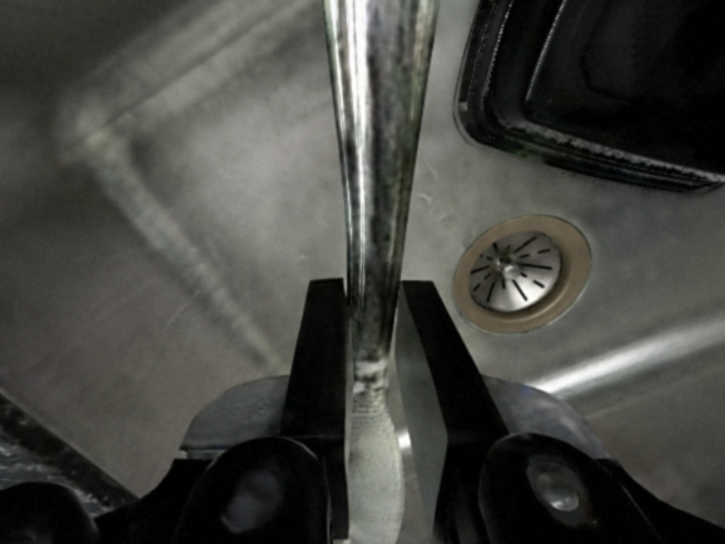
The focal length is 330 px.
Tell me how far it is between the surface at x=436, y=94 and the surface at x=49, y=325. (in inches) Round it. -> roughly 11 in
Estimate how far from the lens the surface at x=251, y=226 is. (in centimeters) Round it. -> roughly 25 cm
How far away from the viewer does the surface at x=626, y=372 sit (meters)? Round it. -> roughly 0.32 m
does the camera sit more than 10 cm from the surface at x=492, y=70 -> yes
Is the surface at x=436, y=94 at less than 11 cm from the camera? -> no
